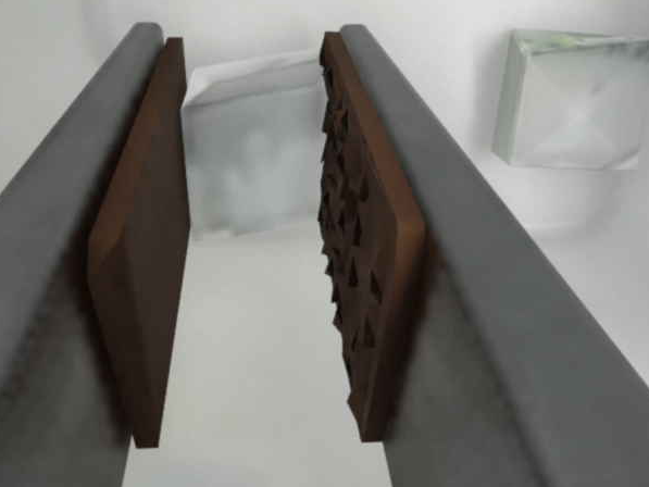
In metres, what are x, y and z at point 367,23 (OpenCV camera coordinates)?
(0.008, -0.040, 0.102)

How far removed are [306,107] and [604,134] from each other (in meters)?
0.057

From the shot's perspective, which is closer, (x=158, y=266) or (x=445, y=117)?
(x=158, y=266)

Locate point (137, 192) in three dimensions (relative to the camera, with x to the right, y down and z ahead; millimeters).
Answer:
(-15, -4, 44)

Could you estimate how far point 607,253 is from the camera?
0.117 m

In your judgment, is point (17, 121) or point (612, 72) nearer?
point (17, 121)

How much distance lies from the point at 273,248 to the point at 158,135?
67mm

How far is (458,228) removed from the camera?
0.125 ft

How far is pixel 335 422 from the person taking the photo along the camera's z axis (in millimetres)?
83

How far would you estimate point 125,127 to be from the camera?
52 millimetres

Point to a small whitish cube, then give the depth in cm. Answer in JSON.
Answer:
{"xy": [269, 142], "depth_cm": 7.4}

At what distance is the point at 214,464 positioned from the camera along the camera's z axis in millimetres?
77

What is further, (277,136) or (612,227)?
(612,227)

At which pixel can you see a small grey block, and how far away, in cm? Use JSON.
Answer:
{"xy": [569, 115], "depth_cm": 9.7}

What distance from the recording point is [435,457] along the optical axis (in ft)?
0.126

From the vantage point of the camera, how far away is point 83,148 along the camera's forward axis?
0.044 metres

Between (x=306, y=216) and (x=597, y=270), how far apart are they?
0.065 m

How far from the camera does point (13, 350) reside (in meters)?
0.028

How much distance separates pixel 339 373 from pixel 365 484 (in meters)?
0.019
